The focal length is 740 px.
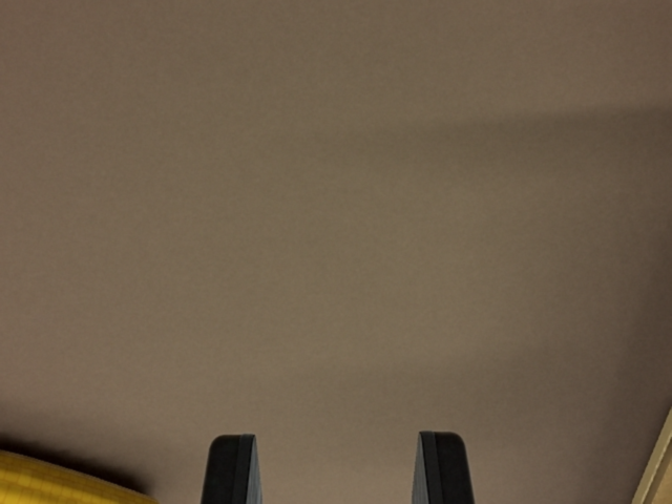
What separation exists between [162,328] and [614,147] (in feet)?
0.655

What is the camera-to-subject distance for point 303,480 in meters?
0.394

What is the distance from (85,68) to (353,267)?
130 millimetres

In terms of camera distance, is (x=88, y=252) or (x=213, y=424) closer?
(x=88, y=252)

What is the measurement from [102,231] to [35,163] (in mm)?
36

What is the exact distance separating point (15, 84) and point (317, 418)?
0.208 m

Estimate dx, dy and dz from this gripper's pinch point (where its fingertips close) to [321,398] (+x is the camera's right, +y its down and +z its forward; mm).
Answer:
(-7, 38, 243)

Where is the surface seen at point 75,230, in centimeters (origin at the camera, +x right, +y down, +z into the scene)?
(-9.9, -0.8, 27.9)

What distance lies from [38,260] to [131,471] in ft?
0.452

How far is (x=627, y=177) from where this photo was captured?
29.9cm

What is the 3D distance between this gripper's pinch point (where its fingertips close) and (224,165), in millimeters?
175

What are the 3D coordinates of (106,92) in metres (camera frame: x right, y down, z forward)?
(-0.077, -0.054, 0.247)

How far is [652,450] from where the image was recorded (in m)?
0.421

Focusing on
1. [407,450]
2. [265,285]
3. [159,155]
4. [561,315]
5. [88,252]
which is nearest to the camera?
[159,155]

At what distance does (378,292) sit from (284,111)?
0.096 m

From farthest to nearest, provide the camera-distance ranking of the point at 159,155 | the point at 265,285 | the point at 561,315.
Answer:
the point at 561,315 → the point at 265,285 → the point at 159,155

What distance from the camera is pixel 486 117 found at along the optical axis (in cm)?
27.3

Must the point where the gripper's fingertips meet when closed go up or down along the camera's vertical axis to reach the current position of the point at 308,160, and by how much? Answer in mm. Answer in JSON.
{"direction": "up", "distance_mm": 67}

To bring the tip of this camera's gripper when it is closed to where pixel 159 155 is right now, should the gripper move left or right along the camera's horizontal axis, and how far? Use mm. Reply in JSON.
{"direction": "left", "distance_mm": 64}

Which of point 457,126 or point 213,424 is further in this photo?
point 213,424

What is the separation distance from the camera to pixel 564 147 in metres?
0.286

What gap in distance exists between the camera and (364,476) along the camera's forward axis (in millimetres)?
399

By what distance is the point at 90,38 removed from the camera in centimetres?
23.6

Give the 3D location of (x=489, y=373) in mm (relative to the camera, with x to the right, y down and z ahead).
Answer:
(75, 60, 361)

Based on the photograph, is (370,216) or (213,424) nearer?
(370,216)

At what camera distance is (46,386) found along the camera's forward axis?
327mm

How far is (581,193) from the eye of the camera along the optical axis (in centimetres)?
30.0
